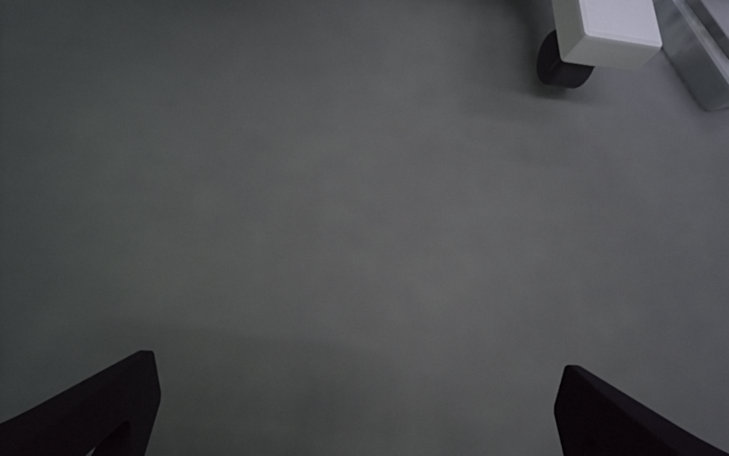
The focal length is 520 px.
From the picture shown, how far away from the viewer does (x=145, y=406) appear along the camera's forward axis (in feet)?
0.355

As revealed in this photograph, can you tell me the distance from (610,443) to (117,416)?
90 millimetres

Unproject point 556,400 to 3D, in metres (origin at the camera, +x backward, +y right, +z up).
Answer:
(-0.117, 0.043, -0.039)

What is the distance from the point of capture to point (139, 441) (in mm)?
106

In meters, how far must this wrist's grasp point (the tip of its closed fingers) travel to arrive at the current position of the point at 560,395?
0.045

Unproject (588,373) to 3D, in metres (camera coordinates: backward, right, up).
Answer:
(-0.106, 0.046, -0.030)

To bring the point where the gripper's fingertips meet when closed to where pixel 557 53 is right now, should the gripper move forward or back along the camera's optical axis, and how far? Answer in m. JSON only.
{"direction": "forward", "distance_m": 0.244}

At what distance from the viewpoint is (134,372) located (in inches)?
4.00

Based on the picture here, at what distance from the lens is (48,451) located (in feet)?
0.248

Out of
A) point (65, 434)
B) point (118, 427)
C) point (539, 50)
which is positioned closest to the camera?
point (65, 434)

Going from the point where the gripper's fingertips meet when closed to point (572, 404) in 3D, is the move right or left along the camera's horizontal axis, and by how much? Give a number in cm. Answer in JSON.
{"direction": "right", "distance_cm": 4.5}

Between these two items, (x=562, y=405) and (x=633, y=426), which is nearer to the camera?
(x=633, y=426)

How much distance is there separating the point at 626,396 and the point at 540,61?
1.118ft

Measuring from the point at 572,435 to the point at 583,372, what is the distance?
1.3 centimetres

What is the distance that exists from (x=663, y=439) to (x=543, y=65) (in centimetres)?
35.0

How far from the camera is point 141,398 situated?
10.6cm

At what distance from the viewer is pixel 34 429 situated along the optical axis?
74 mm

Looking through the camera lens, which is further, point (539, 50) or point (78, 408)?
point (539, 50)

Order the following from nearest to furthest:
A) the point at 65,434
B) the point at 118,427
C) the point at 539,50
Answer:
the point at 65,434
the point at 118,427
the point at 539,50

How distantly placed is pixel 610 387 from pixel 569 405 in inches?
0.53

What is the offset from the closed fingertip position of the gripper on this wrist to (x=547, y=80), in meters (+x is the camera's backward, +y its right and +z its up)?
(-0.261, 0.135, 0.141)

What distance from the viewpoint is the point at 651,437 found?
8.1 centimetres

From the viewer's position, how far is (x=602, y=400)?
9.5cm

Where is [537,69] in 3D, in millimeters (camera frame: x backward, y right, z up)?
(-390, 131, 120)

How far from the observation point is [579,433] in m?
0.105

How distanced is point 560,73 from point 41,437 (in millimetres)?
371
